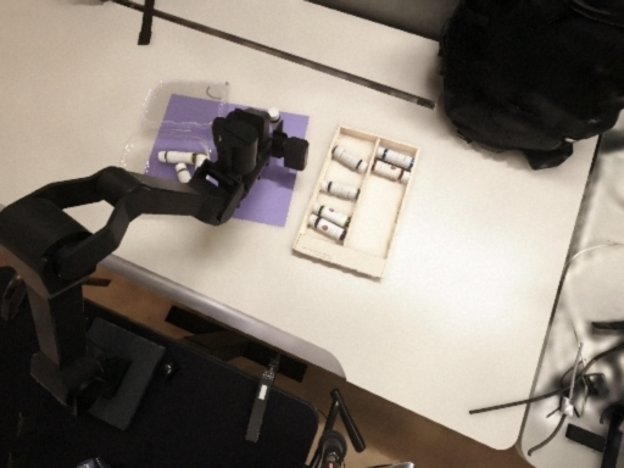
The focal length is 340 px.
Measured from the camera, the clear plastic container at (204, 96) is 768 mm away.
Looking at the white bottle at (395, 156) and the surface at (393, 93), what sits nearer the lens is the white bottle at (395, 156).
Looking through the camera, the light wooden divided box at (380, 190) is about 711 mm away.
